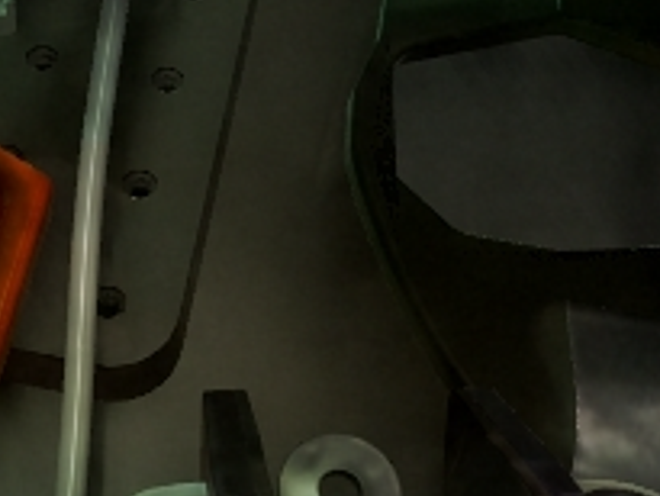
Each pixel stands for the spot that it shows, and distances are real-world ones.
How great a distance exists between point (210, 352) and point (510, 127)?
0.082 metres

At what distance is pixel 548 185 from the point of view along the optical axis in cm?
22.4

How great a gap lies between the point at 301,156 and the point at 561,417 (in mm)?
71

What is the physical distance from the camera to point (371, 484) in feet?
0.595

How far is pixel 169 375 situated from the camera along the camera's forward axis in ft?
0.619

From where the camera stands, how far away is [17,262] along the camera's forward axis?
0.558 feet

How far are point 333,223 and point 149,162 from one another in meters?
0.038

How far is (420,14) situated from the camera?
23.4cm

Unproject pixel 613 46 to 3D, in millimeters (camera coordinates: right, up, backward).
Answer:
(60, 43, -242)

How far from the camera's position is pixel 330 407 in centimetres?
19.1

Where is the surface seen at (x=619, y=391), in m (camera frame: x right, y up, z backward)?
(0.048, -0.024, -0.191)

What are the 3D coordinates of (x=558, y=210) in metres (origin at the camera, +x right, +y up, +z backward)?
(0.044, 0.007, -0.221)

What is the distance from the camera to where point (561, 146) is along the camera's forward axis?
0.229m

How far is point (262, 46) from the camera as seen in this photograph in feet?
0.762

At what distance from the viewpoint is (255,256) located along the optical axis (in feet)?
0.672
